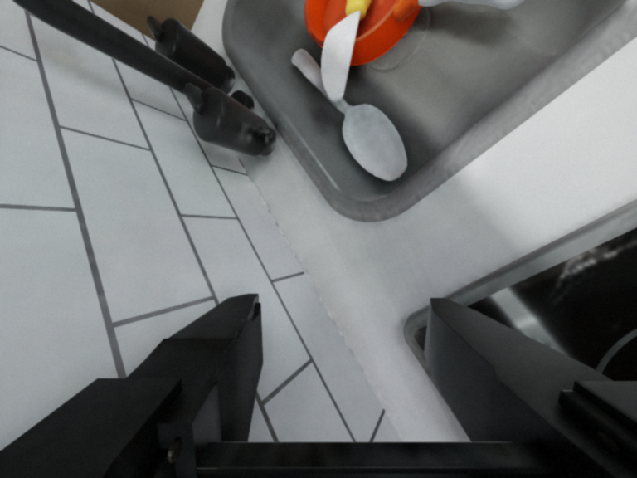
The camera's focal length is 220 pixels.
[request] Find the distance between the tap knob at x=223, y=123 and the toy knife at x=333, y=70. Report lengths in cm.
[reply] 9 centimetres
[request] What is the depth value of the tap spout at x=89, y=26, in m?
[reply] 0.11 metres
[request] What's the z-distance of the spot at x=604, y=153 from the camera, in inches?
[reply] 3 inches
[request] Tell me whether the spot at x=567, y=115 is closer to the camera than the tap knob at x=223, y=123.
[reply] Yes
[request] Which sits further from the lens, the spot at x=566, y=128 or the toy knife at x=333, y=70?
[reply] The toy knife at x=333, y=70
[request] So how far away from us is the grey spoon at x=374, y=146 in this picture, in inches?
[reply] 7 inches
